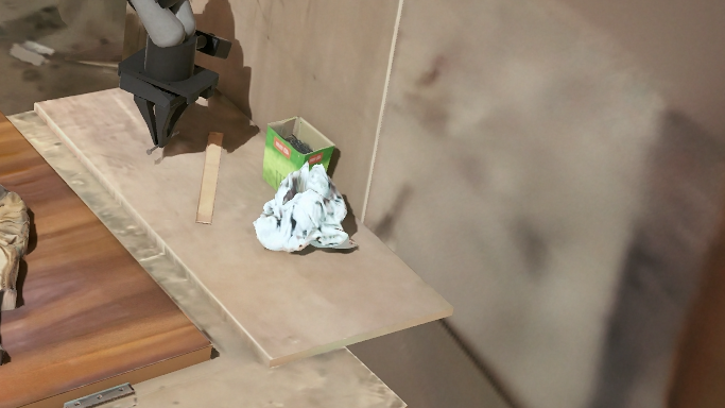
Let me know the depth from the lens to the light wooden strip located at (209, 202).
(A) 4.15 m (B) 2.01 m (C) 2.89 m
(B) 2.01 m

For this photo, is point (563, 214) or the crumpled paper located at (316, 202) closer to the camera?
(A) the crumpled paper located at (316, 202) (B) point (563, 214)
(A) the crumpled paper located at (316, 202)

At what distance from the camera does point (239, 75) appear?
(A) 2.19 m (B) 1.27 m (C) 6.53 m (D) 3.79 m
(A) 2.19 m

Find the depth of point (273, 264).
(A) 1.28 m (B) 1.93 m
(B) 1.93 m

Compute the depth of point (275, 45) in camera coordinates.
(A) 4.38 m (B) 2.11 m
(B) 2.11 m

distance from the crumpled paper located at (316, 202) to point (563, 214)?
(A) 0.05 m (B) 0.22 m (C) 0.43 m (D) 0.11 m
(C) 0.43 m

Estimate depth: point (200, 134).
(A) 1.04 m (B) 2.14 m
(B) 2.14 m

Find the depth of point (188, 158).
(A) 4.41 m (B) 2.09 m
(B) 2.09 m

